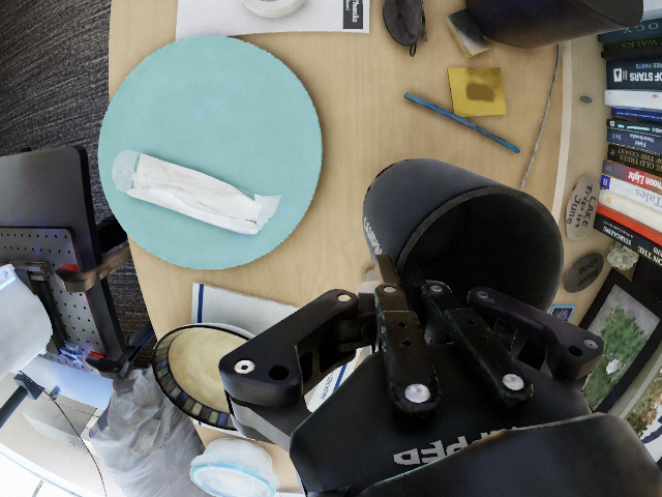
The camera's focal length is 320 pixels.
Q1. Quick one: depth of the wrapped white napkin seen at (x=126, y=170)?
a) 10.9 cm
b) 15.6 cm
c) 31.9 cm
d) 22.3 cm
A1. c

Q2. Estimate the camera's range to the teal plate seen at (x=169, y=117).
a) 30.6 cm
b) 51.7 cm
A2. a

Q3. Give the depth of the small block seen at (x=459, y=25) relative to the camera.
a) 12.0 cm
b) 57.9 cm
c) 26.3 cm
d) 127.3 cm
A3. c

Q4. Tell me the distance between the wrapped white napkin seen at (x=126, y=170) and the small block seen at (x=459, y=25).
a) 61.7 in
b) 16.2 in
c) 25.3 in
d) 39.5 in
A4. b

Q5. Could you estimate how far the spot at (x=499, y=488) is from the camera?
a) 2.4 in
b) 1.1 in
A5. b

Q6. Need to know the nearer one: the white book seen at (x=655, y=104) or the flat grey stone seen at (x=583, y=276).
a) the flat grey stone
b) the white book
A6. b

